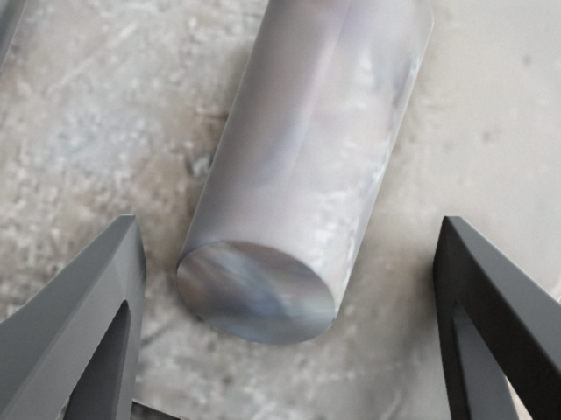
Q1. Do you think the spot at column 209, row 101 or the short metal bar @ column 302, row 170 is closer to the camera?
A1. short metal bar @ column 302, row 170

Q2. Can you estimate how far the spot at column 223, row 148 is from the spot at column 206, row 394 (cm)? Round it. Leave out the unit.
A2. 5

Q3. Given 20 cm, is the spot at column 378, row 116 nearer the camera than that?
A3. Yes.

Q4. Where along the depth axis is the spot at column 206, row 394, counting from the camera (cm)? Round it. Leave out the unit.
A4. 12

